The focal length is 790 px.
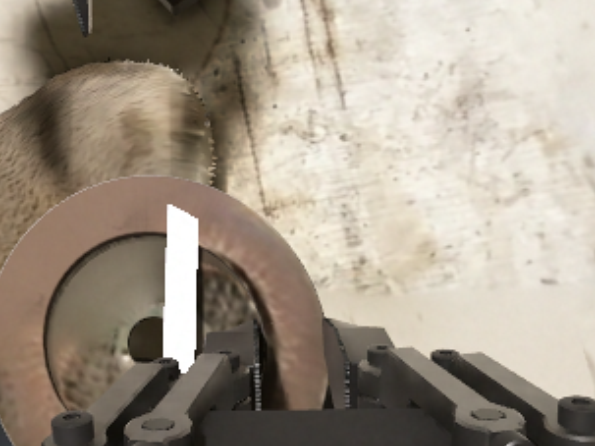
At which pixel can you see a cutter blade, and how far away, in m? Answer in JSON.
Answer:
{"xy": [181, 327], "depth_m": 0.224}

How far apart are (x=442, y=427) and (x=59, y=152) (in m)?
0.254

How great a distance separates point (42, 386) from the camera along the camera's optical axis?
0.218 metres

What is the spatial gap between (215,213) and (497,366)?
0.112m

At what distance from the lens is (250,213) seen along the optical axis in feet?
0.781

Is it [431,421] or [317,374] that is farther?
[317,374]

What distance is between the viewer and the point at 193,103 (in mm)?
360

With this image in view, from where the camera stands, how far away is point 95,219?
0.233 m

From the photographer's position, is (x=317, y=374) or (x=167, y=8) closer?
(x=317, y=374)

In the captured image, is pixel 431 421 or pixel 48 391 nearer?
pixel 431 421

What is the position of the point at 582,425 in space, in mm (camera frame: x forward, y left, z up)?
(119, -42, -30)

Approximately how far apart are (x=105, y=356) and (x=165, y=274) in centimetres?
3.2

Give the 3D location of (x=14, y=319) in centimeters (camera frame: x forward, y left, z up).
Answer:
(22.4, 8.2, -2.8)

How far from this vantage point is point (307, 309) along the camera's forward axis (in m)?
0.230

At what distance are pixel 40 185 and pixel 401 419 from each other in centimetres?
24.8

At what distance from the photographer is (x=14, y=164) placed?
347mm

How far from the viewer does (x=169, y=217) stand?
0.233 meters

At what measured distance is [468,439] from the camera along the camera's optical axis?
0.122 m
